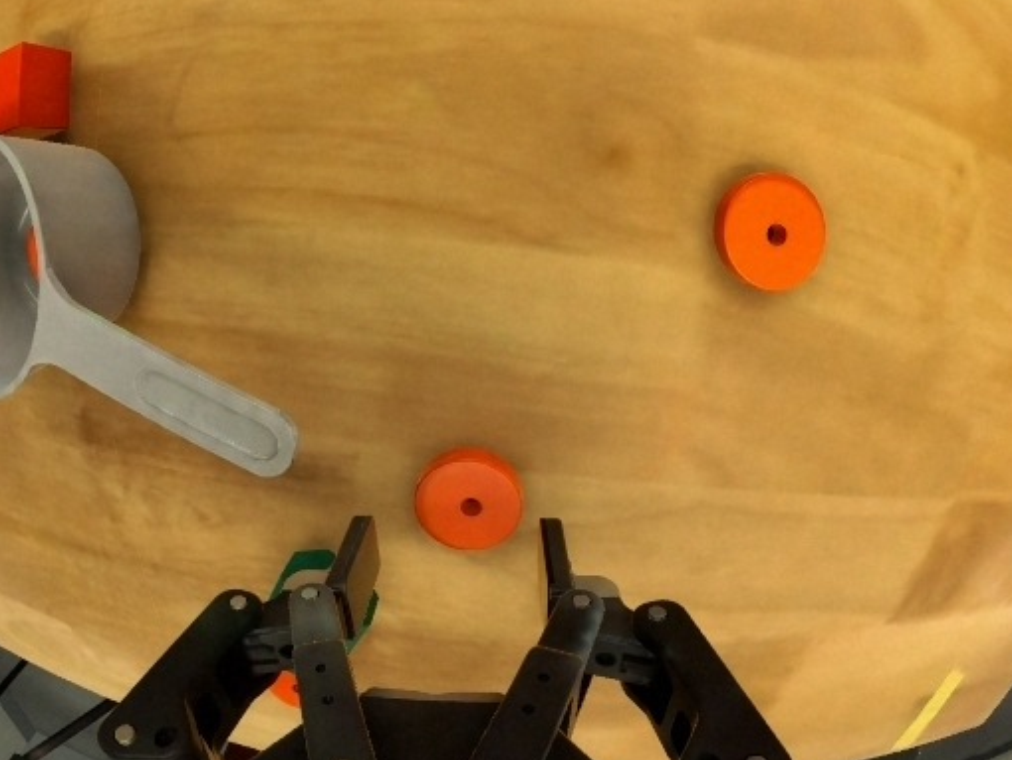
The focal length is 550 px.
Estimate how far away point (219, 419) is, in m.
0.126
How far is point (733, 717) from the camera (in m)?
0.089
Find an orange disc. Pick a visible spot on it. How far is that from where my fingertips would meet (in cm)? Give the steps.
Where the fingertips would meet: pixel (457, 536), depth ≈ 17.6 cm
Orange disc: pixel (501, 503), depth ≈ 18.3 cm
Ahead = object depth - fingertip depth = 18.3 - 17.6 = 0.7 cm
Right of the fingertips ≈ 1.4 cm
Down from the fingertips ≈ -1.0 cm
Total distance = √(ahead² + right² + down²) = √(0.7² + 1.4² + (-1.0)²) = 1.9 cm
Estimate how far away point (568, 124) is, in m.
0.151
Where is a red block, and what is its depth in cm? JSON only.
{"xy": [6, 96], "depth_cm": 11.6}
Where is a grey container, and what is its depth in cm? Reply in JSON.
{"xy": [32, 326], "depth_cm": 16.1}
